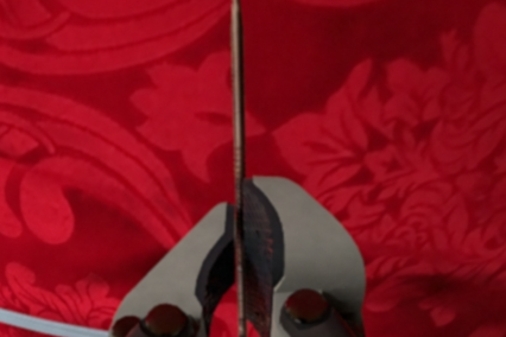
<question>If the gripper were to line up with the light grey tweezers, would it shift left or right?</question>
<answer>left</answer>
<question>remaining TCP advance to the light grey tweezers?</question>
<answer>1.0 cm</answer>
